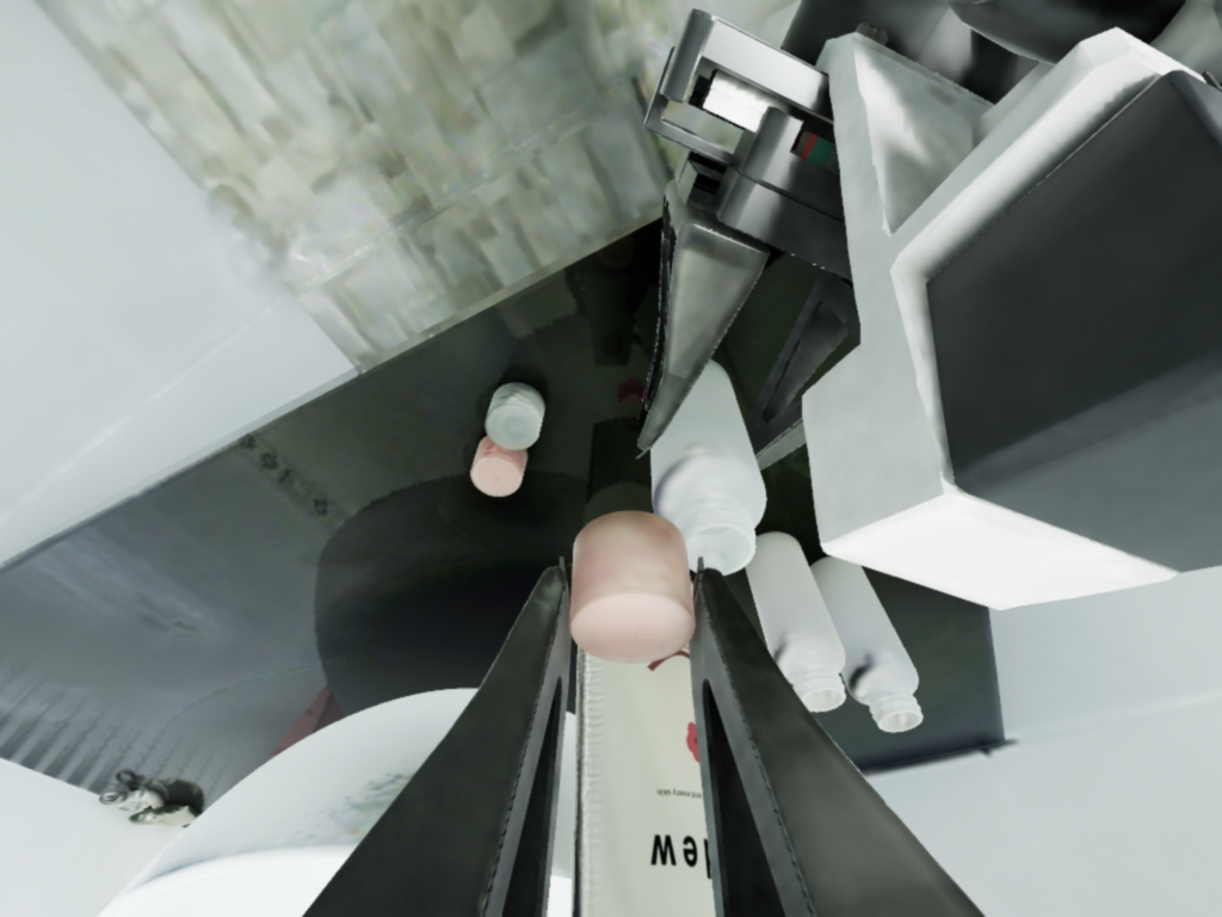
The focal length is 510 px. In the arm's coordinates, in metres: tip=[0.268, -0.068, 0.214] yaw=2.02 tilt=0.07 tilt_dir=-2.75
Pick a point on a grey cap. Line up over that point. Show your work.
Grey cap: pixel (507, 423)
Going straight down, the gripper lands at: (618, 330)
Offset right in the image ~ -0.047 m
Offset up in the image ~ -0.033 m
Image right, in the arm's axes = (cos(yaw), sin(yaw)) = (cos(2.02), sin(2.02)) = (-0.434, 0.901)
Image up, in the arm's axes = (-sin(yaw), cos(yaw)) = (-0.901, -0.434)
Move = offset right * image right + offset up * image up = -0.047 * (-0.434, 0.901) + (-0.033) * (-0.901, -0.434) = (0.050, -0.028) m
Goal = tip + move = (0.268, -0.068) + (0.050, -0.028) = (0.318, -0.096) m
Distance to move = sqrt(0.050**2 + (-0.028)**2) = 0.057 m
Lined up to begin with (within 0.02 m)? 0.057 >= 0.02, so no
